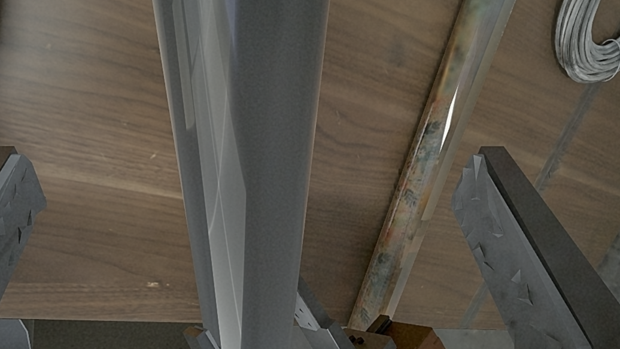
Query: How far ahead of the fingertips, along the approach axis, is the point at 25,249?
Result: 4.4 in
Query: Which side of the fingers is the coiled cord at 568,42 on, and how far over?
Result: right: 11.1 in
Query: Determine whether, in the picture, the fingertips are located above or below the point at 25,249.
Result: above
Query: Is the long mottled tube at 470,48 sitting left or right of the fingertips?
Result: right
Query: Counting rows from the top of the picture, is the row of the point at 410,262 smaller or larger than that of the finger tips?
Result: larger
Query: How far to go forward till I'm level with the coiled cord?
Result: 12.1 in
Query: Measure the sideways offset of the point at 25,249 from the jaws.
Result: left: 6.0 in
